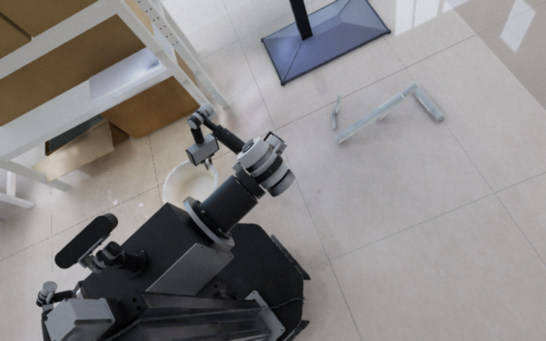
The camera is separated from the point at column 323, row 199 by 173 centimetres.
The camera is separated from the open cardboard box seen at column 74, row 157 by 212 centimetres.
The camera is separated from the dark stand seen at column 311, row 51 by 205 centimetres.
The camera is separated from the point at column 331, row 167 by 178 centimetres.
